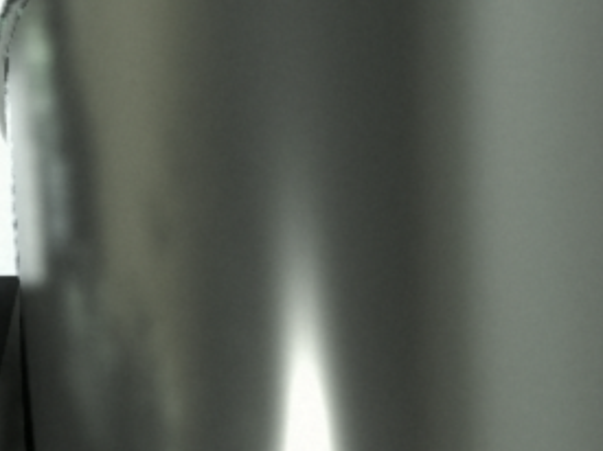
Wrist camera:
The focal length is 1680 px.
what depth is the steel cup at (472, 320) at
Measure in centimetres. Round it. About 12 cm
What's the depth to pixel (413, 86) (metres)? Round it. About 0.13 m
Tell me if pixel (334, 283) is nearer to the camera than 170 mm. Yep
